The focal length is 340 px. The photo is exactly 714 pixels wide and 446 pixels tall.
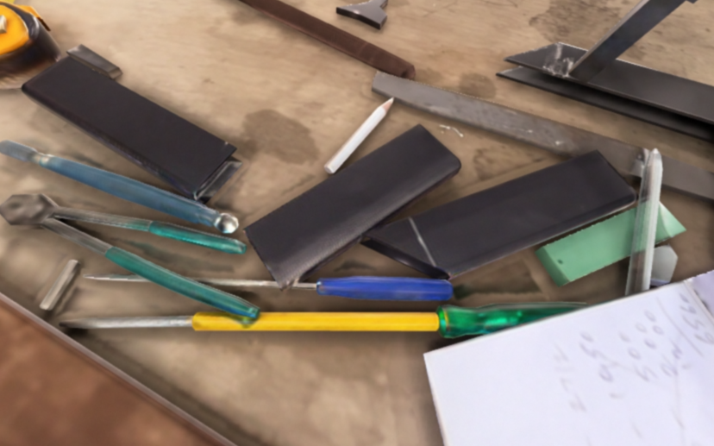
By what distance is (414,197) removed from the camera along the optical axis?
19.6 centimetres

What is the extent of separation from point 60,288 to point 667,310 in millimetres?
296

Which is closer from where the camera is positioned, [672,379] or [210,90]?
[672,379]

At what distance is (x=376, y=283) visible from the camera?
17.4 cm

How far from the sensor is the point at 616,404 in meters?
0.15

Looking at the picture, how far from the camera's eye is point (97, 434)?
13.8 centimetres

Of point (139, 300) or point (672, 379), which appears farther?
point (139, 300)

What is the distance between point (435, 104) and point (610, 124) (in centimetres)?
12.9

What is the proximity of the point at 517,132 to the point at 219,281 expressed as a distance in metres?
0.21

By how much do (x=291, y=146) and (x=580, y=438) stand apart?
8.19 inches

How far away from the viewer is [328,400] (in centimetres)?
16.1

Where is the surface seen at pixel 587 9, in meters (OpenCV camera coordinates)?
(0.213, -0.199, 0.312)

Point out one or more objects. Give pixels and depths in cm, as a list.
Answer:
- flat grey metal strip (540,127): 23.6 cm
- black metal bar (618,83): 24.4 cm
- yellow handled screwdriver (470,320): 16.6 cm

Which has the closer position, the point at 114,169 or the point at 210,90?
the point at 114,169

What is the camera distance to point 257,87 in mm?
247

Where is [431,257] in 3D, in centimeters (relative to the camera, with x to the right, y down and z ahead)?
(3.8, 1.7, 17.8)

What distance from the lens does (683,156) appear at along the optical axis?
0.24 m

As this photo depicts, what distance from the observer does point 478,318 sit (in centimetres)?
16.7
